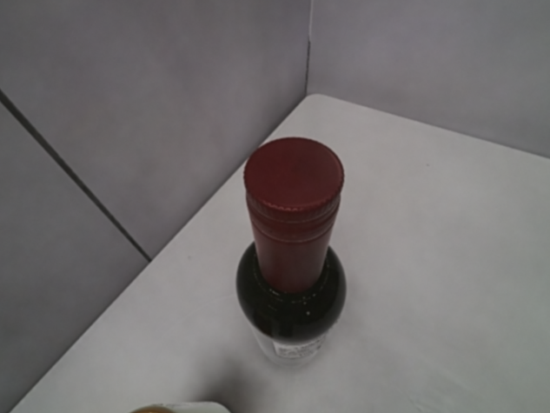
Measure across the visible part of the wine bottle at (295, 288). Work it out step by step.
Actual size ≈ 5.6 cm
Edge pixels: (235, 286), (346, 290)
Size in pixels = √((346 − 235)² + (290 − 286)²) = 111 px
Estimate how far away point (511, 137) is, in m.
0.375
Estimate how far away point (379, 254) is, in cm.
30.1
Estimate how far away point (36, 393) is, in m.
0.251
